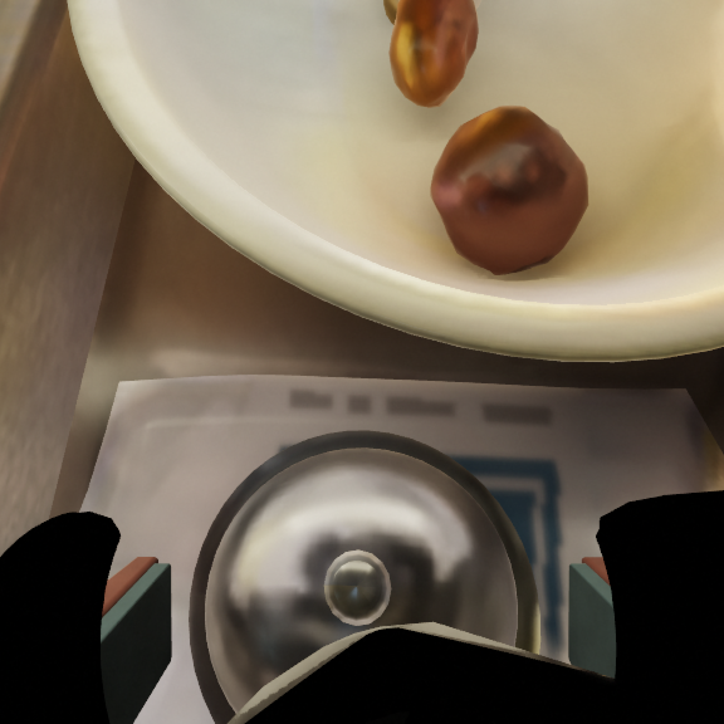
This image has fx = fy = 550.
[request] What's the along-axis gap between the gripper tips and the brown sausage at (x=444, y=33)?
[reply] about 3.0 inches
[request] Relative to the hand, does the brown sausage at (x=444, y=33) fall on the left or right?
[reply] right
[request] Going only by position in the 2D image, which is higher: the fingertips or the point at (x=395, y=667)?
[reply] the fingertips
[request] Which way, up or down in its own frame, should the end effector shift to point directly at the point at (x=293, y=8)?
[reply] up
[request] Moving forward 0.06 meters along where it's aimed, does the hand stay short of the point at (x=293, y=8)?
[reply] yes
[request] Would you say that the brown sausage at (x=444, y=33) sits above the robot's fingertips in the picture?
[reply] yes
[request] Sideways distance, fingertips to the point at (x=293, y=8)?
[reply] 1.1 inches left
